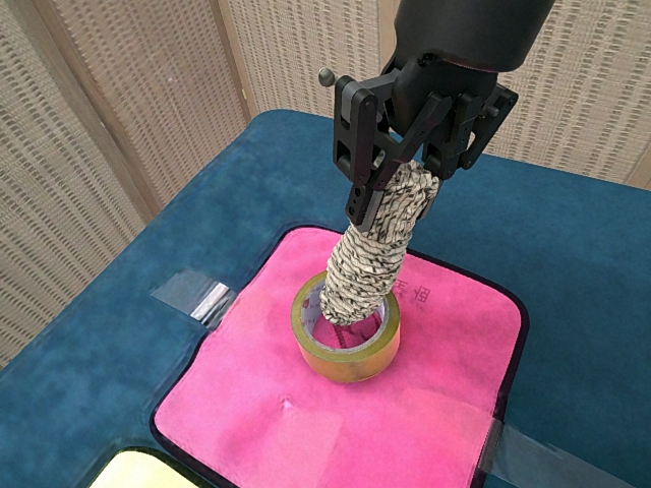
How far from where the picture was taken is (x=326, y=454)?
35.3 cm

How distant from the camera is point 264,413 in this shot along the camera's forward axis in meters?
0.381

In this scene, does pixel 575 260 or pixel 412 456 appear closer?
pixel 412 456

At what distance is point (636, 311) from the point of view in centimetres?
40.5

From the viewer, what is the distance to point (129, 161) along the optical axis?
3.508ft

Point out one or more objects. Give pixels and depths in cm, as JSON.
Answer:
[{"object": "yellow tape roll", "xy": [381, 343], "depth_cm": 35.8}]

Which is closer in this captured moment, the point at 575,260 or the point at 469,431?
the point at 469,431

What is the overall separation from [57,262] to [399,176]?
907 mm

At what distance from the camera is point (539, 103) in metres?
0.980

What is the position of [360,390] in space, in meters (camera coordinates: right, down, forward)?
(0.033, 0.138, 0.384)

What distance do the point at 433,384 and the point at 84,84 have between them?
950 millimetres

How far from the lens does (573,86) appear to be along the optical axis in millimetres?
929

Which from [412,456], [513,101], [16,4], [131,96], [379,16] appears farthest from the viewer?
[131,96]

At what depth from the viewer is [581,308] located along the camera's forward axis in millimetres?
413

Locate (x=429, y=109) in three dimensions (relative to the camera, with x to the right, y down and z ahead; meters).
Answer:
(0.059, -0.076, 0.230)

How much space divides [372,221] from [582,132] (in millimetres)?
974

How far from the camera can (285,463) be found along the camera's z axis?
0.353 m

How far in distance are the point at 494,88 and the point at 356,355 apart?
231mm
